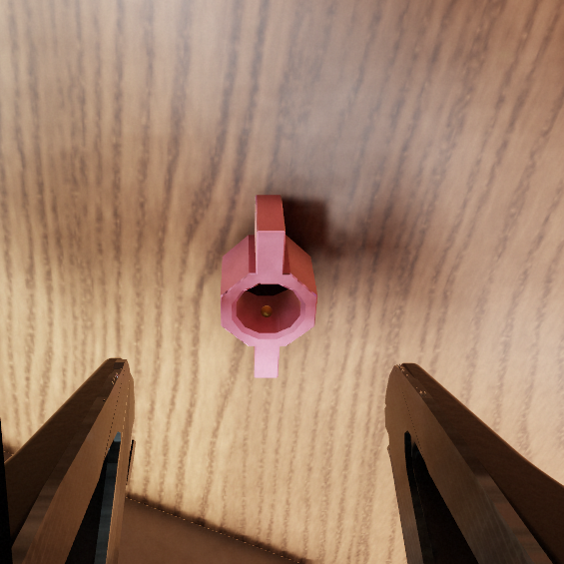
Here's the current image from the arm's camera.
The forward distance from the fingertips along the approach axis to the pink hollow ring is 2.2 cm.
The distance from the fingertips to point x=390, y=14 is 7.7 cm.
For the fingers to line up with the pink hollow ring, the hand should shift 0.3 cm to the right.
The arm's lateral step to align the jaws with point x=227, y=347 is 0.8 cm to the left.
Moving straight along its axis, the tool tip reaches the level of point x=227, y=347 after 3.7 cm.
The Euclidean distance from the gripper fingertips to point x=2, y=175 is 7.4 cm.
